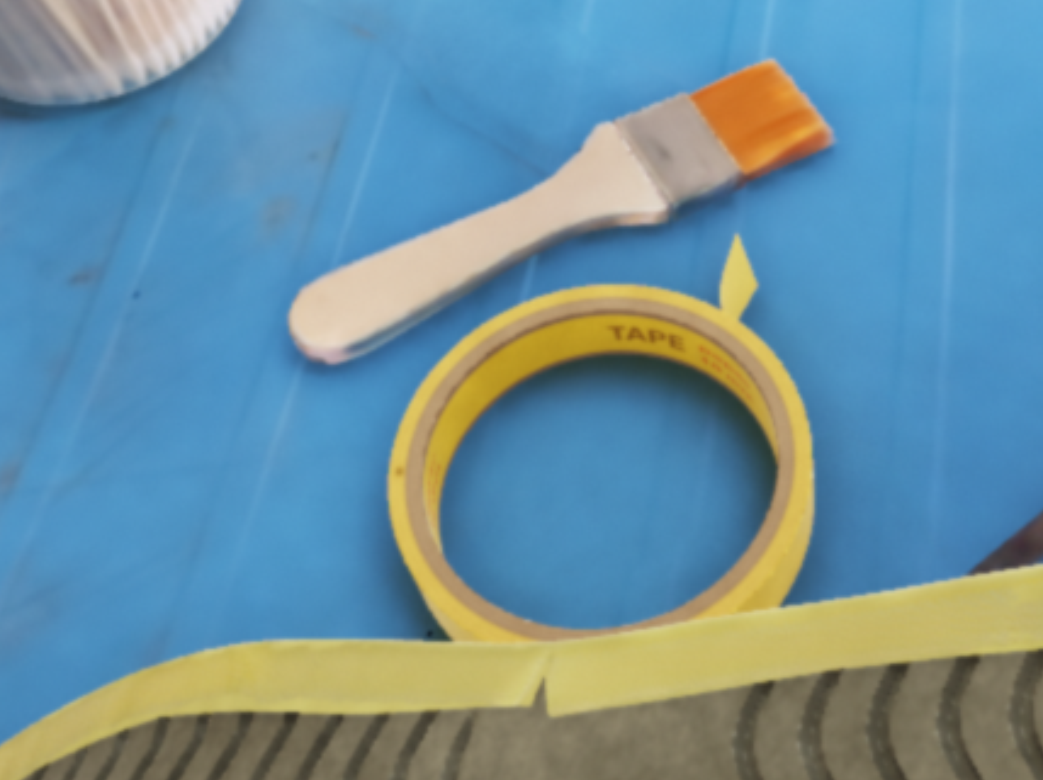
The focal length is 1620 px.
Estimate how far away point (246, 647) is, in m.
0.258
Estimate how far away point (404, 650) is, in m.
0.242
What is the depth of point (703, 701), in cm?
21.4
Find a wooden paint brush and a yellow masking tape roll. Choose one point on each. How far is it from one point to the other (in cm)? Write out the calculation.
Wooden paint brush: at (657, 164), depth: about 39.9 cm
Yellow masking tape roll: at (553, 341), depth: about 36.6 cm
Difference across the image: about 4.8 cm
Depth difference = 39.9 - 36.6 = 3.3 cm
Distance = sqrt(difference across the image^2 + depth difference^2) = sqrt(4.8^2 + 3.3^2) = 5.8 cm
